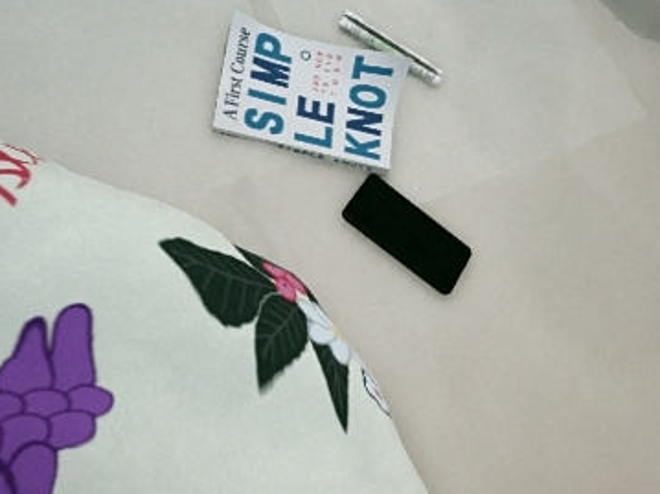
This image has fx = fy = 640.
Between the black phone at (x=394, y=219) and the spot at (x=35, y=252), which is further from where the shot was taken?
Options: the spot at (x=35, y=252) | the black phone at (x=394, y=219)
the black phone at (x=394, y=219)

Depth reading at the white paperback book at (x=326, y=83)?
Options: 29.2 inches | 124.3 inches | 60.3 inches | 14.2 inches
29.2 inches

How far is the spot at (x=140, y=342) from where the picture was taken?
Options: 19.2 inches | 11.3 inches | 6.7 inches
19.2 inches

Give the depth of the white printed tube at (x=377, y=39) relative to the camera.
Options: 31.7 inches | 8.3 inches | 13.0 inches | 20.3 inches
31.7 inches

